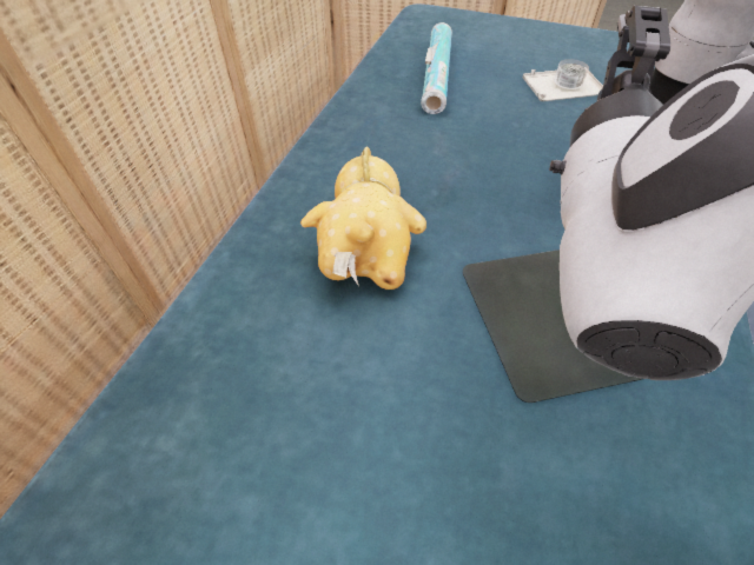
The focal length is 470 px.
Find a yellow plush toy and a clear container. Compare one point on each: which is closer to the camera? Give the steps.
Yellow plush toy: at (378, 227), depth ≈ 56.8 cm
Clear container: at (563, 82), depth ≈ 92.8 cm
Comparison: 56.8 < 92.8
Closer: yellow plush toy
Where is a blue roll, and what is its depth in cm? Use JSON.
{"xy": [437, 87], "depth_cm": 86.0}
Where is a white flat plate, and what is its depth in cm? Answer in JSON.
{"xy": [541, 88], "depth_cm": 94.3}
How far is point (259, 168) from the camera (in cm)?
126.1
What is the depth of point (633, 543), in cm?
43.2
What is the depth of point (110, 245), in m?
0.810
